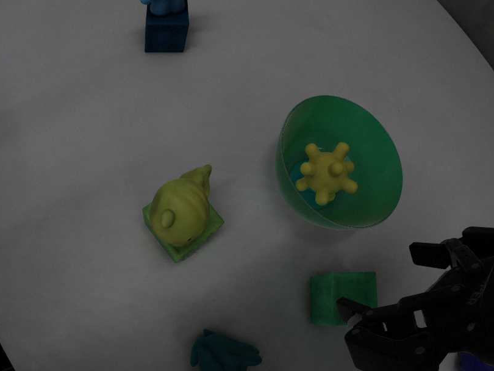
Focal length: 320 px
For the yellow spiky toy located at (329,174) and the teal toy located at (216,357), whose distance to the camera is larger? The yellow spiky toy
Give an estimate of the overall length of the yellow toy located at (181,211). Answer in cm. No need to be exact. 6 cm
